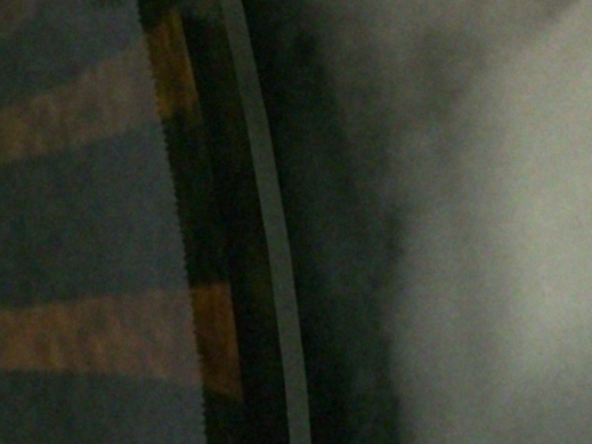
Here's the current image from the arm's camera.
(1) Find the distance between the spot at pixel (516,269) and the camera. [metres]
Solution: The spot at pixel (516,269) appears at a camera distance of 0.105 meters.
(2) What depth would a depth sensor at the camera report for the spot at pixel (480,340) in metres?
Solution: From the lens, the spot at pixel (480,340) is about 0.108 meters away.
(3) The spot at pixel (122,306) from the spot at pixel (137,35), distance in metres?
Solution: A string stretched from the spot at pixel (122,306) to the spot at pixel (137,35) would measure 0.020 meters.
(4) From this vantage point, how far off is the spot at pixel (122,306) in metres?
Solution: The camera is separated from the spot at pixel (122,306) by 0.118 meters.
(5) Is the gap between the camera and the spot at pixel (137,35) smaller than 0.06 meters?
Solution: no
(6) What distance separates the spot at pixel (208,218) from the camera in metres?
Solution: Along the camera's viewing axis, the spot at pixel (208,218) is 0.101 meters out.
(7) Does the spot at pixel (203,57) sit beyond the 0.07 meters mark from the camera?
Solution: yes
